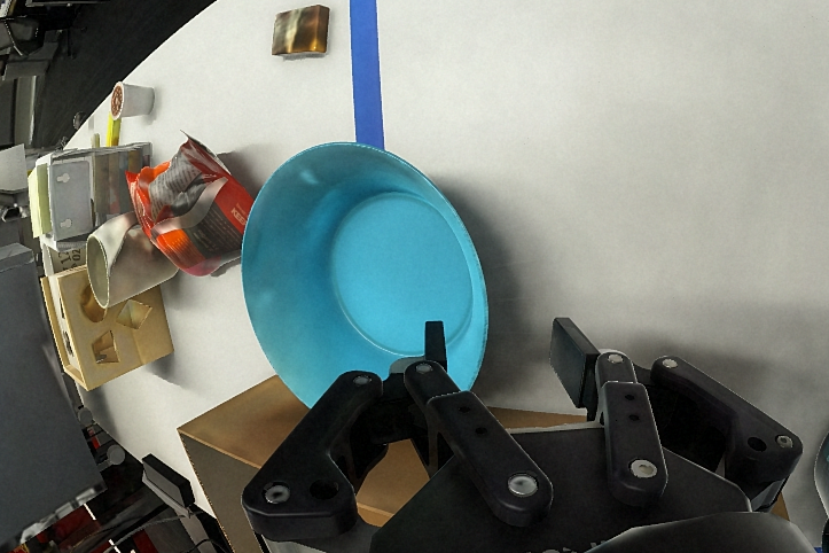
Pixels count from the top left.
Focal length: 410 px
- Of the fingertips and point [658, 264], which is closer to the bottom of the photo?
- The fingertips are closer to the bottom edge than point [658, 264].
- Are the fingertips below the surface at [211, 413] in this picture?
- No.
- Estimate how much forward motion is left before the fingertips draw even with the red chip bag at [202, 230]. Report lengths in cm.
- 15.9cm in the pointing direction.
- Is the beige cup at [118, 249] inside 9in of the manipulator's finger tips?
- no
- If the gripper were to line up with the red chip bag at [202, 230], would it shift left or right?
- Looks like left.
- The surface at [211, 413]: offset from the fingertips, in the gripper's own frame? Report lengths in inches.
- Shift 8.5in left, 4.7in down and 4.2in forward.
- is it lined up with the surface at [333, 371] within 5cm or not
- no
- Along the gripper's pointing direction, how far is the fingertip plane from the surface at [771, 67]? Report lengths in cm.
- Around 2.3cm forward.
